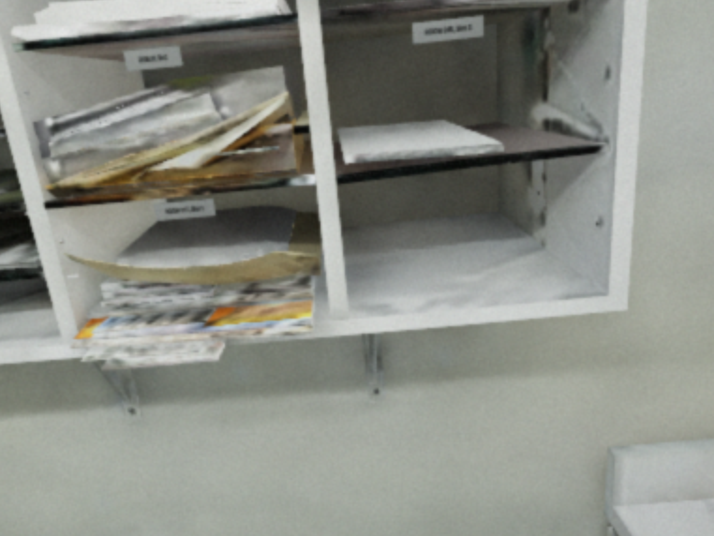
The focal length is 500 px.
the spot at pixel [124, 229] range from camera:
56.6 cm
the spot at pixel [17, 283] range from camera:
61.9 cm
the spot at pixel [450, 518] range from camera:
96.3 cm
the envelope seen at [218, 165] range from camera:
41.2 cm
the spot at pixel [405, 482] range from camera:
92.9 cm
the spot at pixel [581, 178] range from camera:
49.0 cm
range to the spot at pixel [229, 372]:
83.0 cm
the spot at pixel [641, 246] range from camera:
79.5 cm
